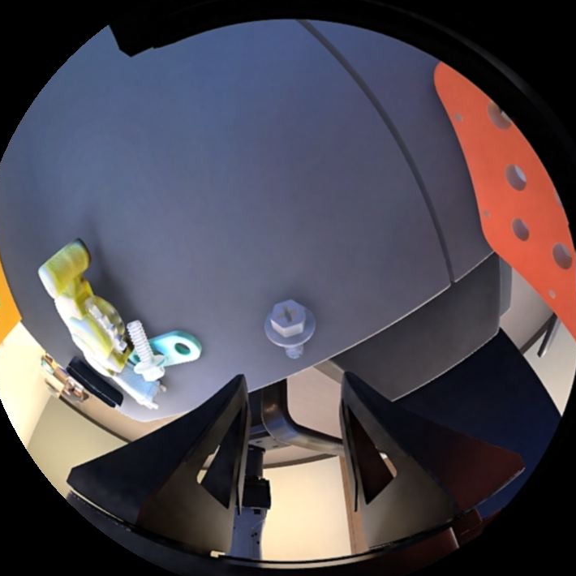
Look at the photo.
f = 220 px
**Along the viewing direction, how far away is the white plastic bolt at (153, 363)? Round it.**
It's roughly 0.16 m from the lens.

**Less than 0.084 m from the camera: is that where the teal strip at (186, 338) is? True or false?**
False.

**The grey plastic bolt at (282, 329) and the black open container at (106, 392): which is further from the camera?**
That would be the black open container.

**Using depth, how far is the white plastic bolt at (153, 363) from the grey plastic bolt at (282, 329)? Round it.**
~0.13 m

